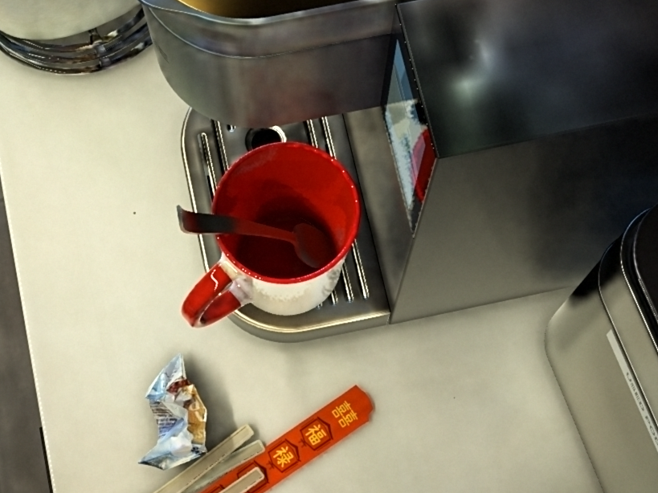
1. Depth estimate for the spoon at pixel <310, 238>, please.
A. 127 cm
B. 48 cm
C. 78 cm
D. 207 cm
C. 78 cm
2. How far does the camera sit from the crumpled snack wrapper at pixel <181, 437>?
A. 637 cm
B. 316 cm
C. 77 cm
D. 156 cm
C. 77 cm
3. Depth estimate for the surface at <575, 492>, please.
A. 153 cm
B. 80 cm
B. 80 cm
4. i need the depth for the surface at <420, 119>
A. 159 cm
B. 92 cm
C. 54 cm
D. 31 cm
C. 54 cm
